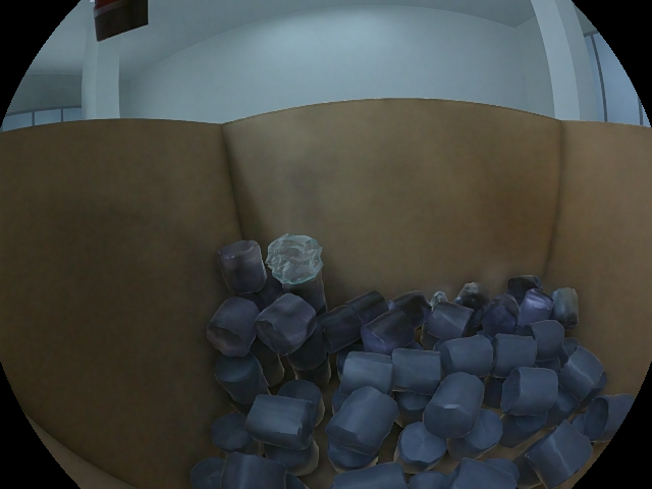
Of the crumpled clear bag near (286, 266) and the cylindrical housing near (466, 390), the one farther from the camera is the crumpled clear bag.
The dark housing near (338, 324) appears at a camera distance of 11.7in.
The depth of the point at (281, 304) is 10.1in.
